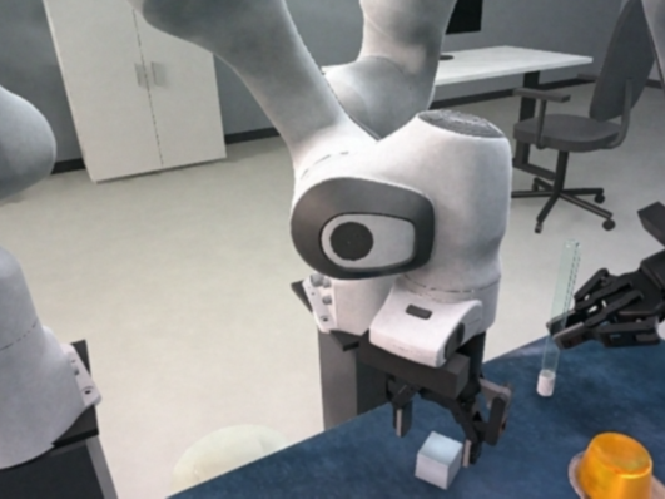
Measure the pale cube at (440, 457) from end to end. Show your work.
Actual size ≈ 5.1 cm
Edge pixels: (429, 482), (449, 437)
Size in pixels = √((449 - 429)² + (482 - 437)²) = 49 px
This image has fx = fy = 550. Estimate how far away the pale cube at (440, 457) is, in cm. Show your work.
Distance = focal length · actual size / size in pixels = 550 · 5.1 / 49 = 57.2 cm
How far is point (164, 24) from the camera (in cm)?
36.7
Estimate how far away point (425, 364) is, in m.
0.426
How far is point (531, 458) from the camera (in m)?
0.613
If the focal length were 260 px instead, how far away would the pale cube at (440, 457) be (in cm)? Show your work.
Distance = focal length · actual size / size in pixels = 260 · 5.1 / 49 = 27.1 cm
